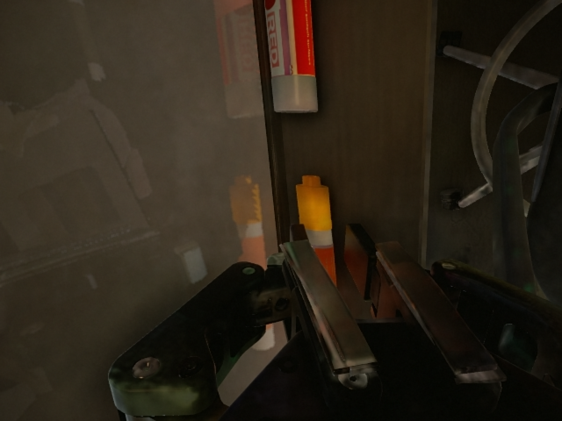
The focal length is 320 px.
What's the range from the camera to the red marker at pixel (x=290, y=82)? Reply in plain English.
Somewhere near 16 cm.
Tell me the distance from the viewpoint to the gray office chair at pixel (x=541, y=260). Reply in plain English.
Depth: 28 cm.
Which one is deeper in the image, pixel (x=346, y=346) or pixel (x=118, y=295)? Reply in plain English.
Farther: pixel (x=118, y=295)
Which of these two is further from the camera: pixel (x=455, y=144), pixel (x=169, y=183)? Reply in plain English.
Pixel (x=455, y=144) lies farther out.
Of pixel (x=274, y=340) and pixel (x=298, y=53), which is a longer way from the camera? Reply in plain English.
Pixel (x=274, y=340).
